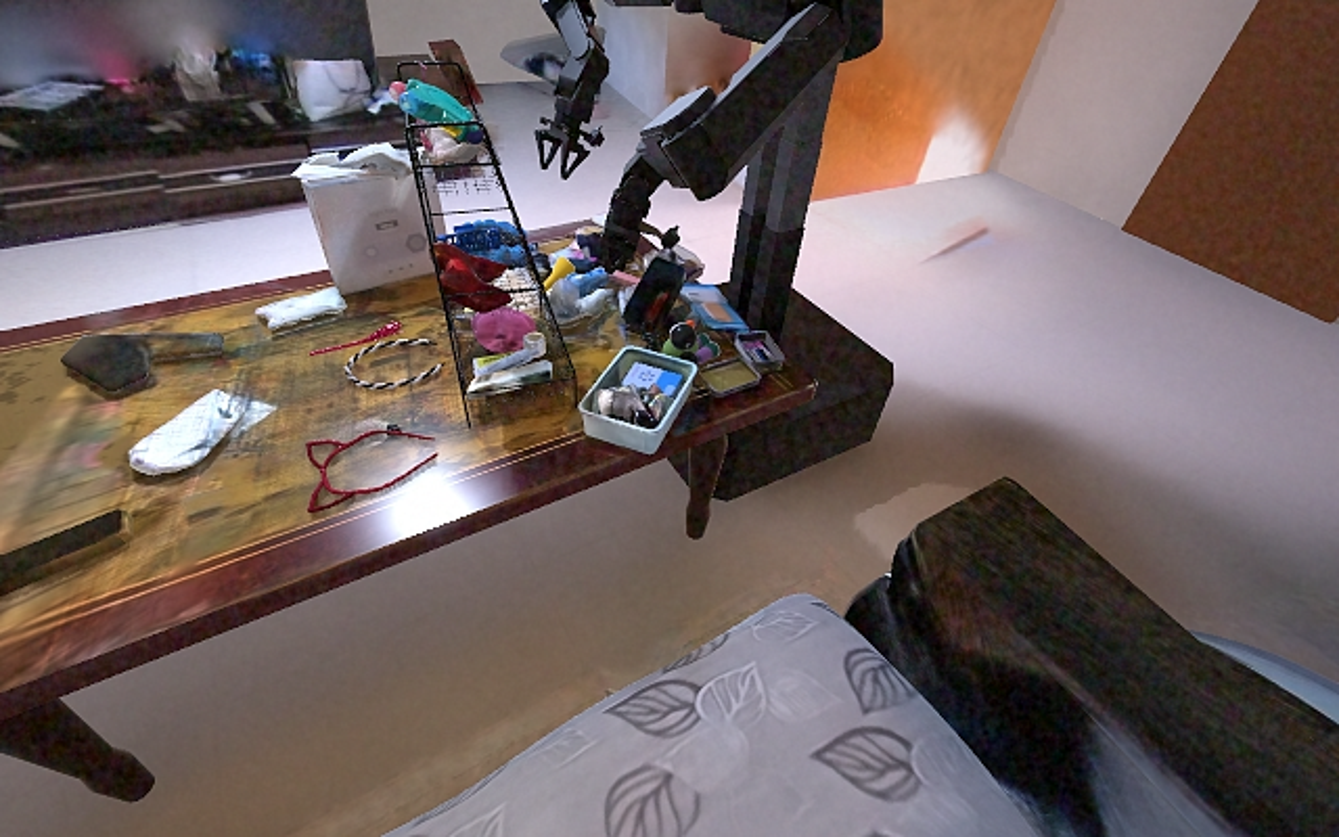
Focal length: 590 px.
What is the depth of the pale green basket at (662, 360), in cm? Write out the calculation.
True size ≈ 14.5 cm
Edges: (594, 383), (679, 412)
Size in pixels = √((679 - 594)² + (412 - 383)²) = 90 px
Distance = focal length · true size / size in pixels = 590 · 14.5 / 90 = 95.1 cm
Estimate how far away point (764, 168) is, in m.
1.294
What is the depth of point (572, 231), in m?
1.463
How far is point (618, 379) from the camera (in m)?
1.032
